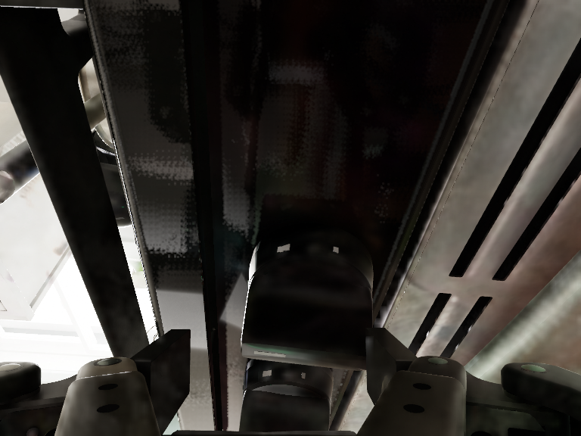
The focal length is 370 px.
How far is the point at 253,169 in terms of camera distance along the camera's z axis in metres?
0.13

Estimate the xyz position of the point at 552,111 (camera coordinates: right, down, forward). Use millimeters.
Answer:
(81, -33, 116)

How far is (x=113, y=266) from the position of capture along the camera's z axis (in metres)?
0.19

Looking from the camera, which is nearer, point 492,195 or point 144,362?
point 144,362

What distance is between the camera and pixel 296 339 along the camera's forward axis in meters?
0.13

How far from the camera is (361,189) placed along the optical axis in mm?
136

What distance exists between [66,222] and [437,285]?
15.4 centimetres

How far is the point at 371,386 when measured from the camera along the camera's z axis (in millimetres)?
121

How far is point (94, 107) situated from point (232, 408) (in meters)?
0.28

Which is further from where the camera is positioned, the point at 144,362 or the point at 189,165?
the point at 189,165

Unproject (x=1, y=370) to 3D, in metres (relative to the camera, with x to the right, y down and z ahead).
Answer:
(-0.059, 0.031, 0.077)

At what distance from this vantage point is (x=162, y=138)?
4.46 inches

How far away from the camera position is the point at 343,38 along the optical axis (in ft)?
0.34

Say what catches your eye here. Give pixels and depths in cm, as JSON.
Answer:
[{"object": "stove knob", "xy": [292, 309], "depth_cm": 13.7}]

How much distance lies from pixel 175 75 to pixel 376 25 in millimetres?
56

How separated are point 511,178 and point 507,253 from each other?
1.36 inches

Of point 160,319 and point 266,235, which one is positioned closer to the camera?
point 266,235

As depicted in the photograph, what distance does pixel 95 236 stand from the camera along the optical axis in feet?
0.54
